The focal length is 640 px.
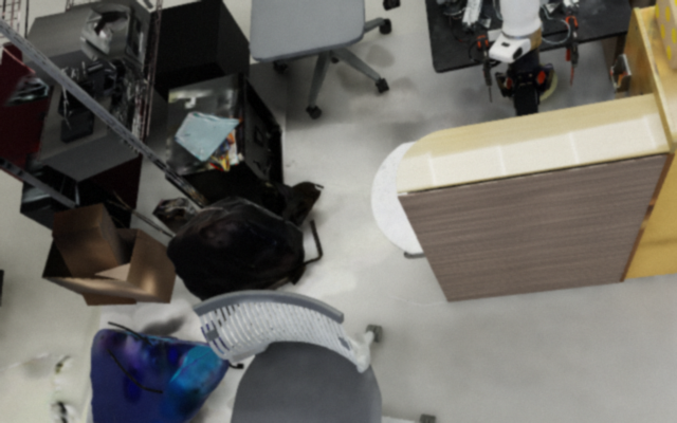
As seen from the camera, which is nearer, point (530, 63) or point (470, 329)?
point (530, 63)

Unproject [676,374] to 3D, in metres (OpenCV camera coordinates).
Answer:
(1.122, 0.543, 2.130)

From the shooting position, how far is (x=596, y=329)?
225.5 centimetres

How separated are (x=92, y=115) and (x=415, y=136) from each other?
1.305 metres

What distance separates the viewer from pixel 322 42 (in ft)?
8.122

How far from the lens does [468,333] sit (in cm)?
237.2

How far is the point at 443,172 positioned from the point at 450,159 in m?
0.039

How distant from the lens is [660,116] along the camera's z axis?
1.461 m

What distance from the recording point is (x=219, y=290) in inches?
102.89

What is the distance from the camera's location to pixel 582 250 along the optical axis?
77.53 inches

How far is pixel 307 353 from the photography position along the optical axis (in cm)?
205.0

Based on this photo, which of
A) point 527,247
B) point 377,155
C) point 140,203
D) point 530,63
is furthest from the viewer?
point 140,203

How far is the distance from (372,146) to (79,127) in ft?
3.972

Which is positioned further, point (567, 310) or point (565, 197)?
point (567, 310)

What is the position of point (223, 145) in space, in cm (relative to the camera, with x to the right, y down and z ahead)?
(-42.9, -24.7, 239.9)

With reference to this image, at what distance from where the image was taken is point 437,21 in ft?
6.864

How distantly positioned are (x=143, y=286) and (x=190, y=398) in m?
0.493

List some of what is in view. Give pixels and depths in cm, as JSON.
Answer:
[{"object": "backpack", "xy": [227, 250], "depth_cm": 240.0}, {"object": "folded cloth", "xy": [205, 131], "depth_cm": 237.7}, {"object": "dark bag", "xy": [272, 195], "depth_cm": 250.9}, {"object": "desk chair", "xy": [303, 368], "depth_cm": 203.3}]
